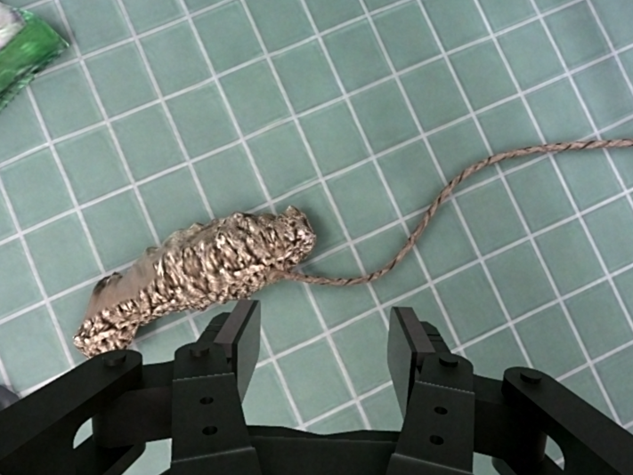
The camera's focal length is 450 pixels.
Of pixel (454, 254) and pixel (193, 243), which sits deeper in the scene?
pixel (454, 254)
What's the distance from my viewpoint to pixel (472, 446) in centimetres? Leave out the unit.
7.3
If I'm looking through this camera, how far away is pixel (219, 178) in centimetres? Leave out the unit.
30.3
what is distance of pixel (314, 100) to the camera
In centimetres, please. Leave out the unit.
30.8
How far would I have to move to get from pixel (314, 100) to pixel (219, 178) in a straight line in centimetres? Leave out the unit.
8.4
